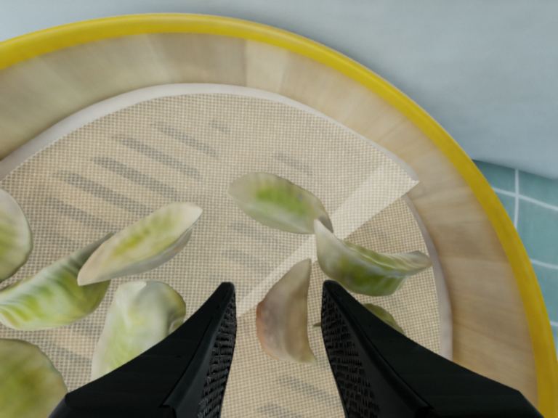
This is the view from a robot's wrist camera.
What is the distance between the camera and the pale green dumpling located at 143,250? Roughly 10.2 cm
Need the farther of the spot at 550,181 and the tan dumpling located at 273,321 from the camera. The spot at 550,181
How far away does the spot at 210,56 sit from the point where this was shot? Roughly 10.9 cm
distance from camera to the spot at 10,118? Roughly 10.4 cm
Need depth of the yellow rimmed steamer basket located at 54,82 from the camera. Roughly 10.2 cm
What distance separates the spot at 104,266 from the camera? Roughly 9.7 cm
